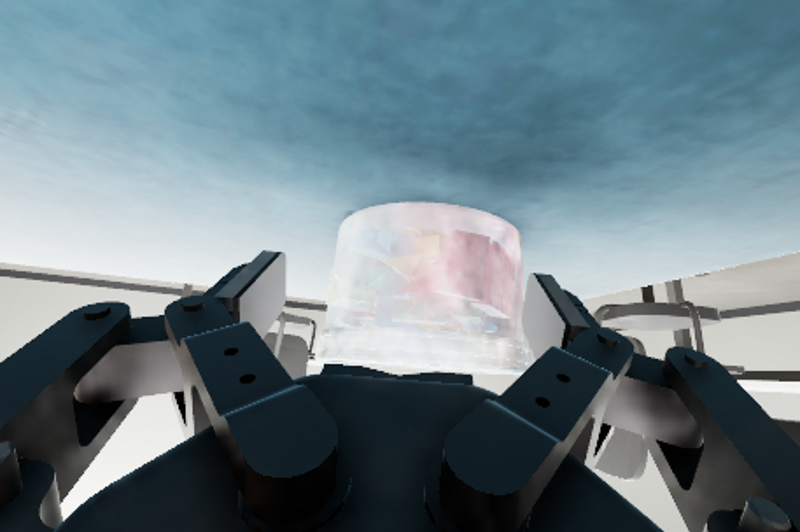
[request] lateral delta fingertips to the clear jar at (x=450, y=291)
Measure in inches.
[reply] right by 0.7
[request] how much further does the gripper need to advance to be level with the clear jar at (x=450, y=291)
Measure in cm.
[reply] 0.9
